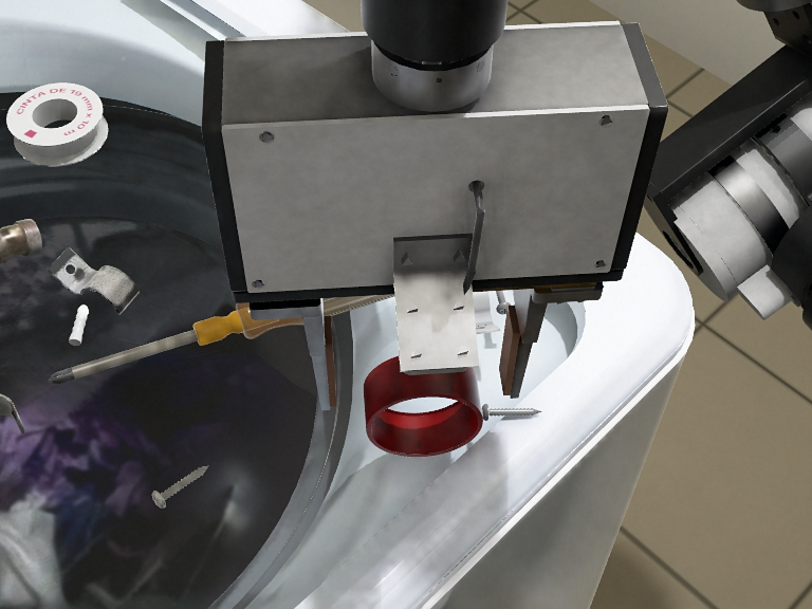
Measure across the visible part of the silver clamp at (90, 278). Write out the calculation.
Physical size ≈ 4.5 cm
Edge pixels: (54, 261), (133, 299)
Size in pixels = sqrt((133 - 54)^2 + (299 - 261)^2) = 88 px
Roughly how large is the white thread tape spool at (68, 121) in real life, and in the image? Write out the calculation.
Physical size ≈ 5.0 cm
Edge pixels: (13, 136), (102, 113)
Size in pixels = sqrt((102 - 13)^2 + (136 - 113)^2) = 92 px
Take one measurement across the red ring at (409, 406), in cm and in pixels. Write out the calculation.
Physical size ≈ 5.1 cm
Edge pixels: (365, 406), (481, 406)
Size in pixels = 481 - 365 = 116 px
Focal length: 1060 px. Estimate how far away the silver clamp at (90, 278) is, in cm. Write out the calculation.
Depth = focal length * physical size / size in pixels = 1060 * 4.5 / 88 = 54.2 cm
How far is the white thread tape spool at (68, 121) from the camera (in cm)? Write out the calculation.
Depth = focal length * physical size / size in pixels = 1060 * 5.0 / 92 = 57.6 cm
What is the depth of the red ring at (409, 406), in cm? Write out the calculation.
Depth = focal length * physical size / size in pixels = 1060 * 5.1 / 116 = 46.6 cm
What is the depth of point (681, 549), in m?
1.46
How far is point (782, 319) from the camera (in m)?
1.68
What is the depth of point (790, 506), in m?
1.49
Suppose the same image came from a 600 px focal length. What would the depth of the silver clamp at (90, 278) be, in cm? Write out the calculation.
Depth = focal length * physical size / size in pixels = 600 * 4.5 / 88 = 30.7 cm
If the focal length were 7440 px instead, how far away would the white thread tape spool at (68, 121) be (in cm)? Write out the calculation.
Depth = focal length * physical size / size in pixels = 7440 * 5.0 / 92 = 404.3 cm
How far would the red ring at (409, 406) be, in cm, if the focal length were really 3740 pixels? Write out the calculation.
Depth = focal length * physical size / size in pixels = 3740 * 5.1 / 116 = 164.4 cm
